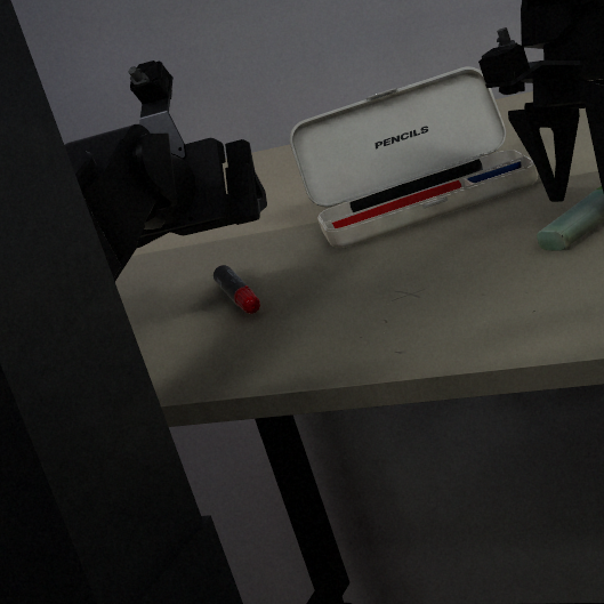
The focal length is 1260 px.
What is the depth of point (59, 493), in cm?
41.4
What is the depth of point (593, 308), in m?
0.823
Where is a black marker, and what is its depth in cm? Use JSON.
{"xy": [227, 283], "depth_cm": 108.3}
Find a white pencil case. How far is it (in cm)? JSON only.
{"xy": [403, 136], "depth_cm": 122.5}
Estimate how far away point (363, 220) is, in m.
1.125
